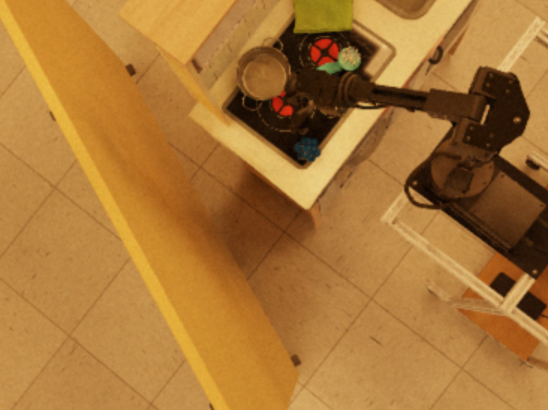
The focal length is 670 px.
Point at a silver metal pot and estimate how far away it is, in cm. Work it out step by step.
Location: (258, 81)
Endpoints: (239, 88), (285, 58)
Span in pixels = sqrt((285 - 239)^2 + (88 - 58)^2) = 55 px
Physical span: about 9.8 cm
Distance = focal length * physical span / span in pixels = 670 * 9.8 / 55 = 119.4 cm
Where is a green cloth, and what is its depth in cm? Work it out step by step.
Location: (322, 8)
Endpoints: (293, 6), (353, 3)
Span in pixels = sqrt((353 - 293)^2 + (6 - 3)^2) = 60 px
Physical span: about 10.8 cm
Distance = focal length * physical span / span in pixels = 670 * 10.8 / 60 = 120.6 cm
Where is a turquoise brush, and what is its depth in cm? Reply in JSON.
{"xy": [348, 57], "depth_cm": 118.1}
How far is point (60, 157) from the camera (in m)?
1.950
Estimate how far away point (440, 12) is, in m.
1.204
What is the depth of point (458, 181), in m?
1.043
